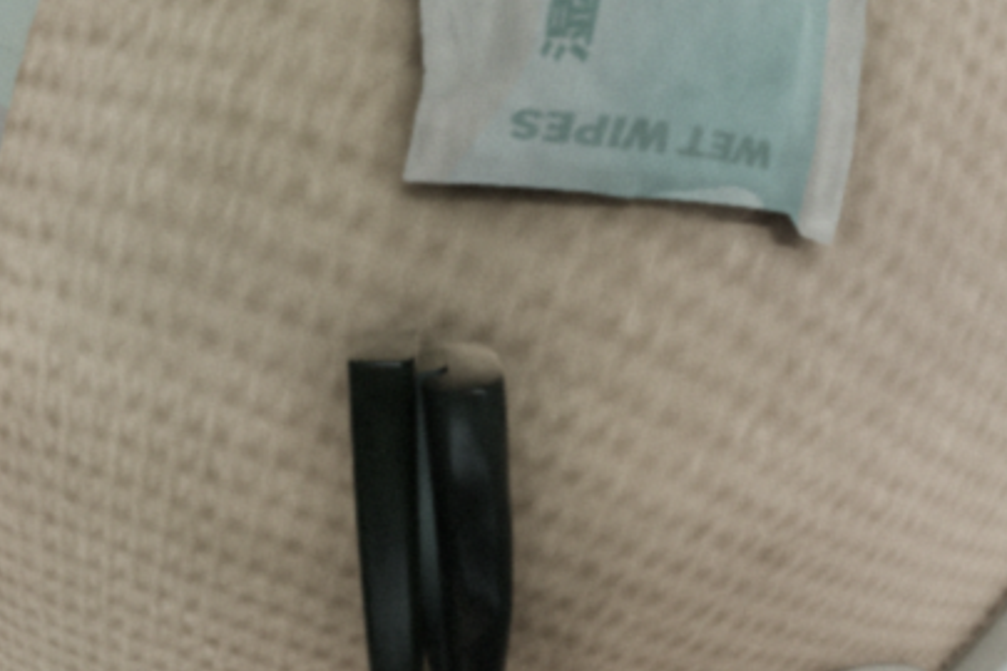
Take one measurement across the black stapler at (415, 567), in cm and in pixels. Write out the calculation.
True size: about 2.8 cm
Endpoints: (358, 571), (511, 562)
Apparent size = sqrt((511 - 358)^2 + (571 - 562)^2) = 153 px
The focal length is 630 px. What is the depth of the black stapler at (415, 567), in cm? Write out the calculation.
Distance from the camera = focal length * true size / apparent size = 630 * 2.8 / 153 = 11.5 cm
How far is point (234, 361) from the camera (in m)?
0.131
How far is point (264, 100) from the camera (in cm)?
11.5
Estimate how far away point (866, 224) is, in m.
0.120
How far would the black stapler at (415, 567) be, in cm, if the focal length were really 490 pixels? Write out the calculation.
Distance from the camera = focal length * true size / apparent size = 490 * 2.8 / 153 = 9.0 cm
